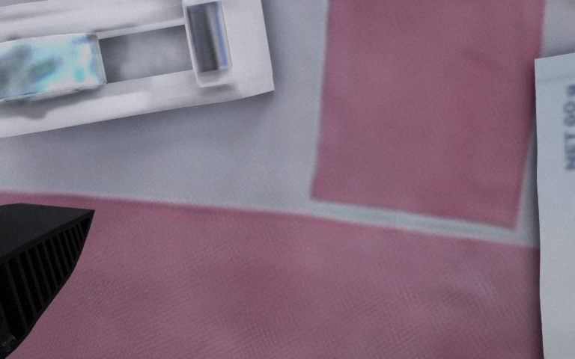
**Question:** Give me the direct distance from the point at <548, 229> to the point at <215, 65>.
A: 15.1 centimeters
B: 22.4 centimeters
C: 10.2 centimeters
**Answer:** A: 15.1 centimeters

**Question:** So how far is the point at <61, 114> from the point at <553, 123>?
A: 18.8 centimeters
B: 11.0 centimeters
**Answer:** A: 18.8 centimeters

**Question:** How much distance separates the camera from the point at <87, 43>?
A: 22.3 centimeters
B: 5.9 centimeters
C: 11.5 centimeters
**Answer:** A: 22.3 centimeters

**Question:** Work out how far the point at <61, 114> is from the camera's viewpoint.
A: 15.2 centimeters
B: 33.4 centimeters
C: 22.5 centimeters
D: 49.5 centimeters
**Answer:** C: 22.5 centimeters

**Question:** How far apart are the point at <203, 75> and the point at <87, 43> in real space, point to point?
A: 6.8 centimeters
B: 4.4 centimeters
**Answer:** B: 4.4 centimeters

**Question:** Would you say the point at <548, 229> sits under 50 centimeters away from the camera?
A: No
B: Yes
**Answer:** B: Yes

